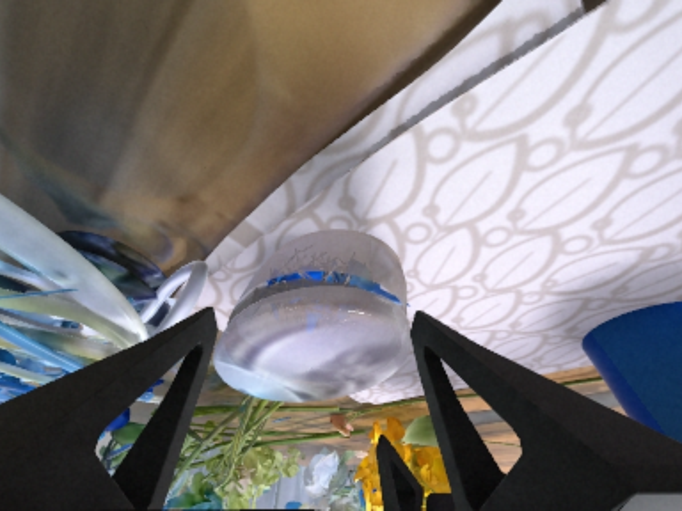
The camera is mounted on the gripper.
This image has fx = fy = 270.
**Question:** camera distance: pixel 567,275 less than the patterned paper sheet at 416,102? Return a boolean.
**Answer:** False

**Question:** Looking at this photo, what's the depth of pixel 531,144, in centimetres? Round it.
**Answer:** 11cm.

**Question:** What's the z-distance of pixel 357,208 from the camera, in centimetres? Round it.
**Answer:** I'd say 13cm.

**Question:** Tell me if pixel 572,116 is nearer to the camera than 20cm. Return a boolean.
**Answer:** True

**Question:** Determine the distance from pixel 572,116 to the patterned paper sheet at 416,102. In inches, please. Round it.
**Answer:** ~2in

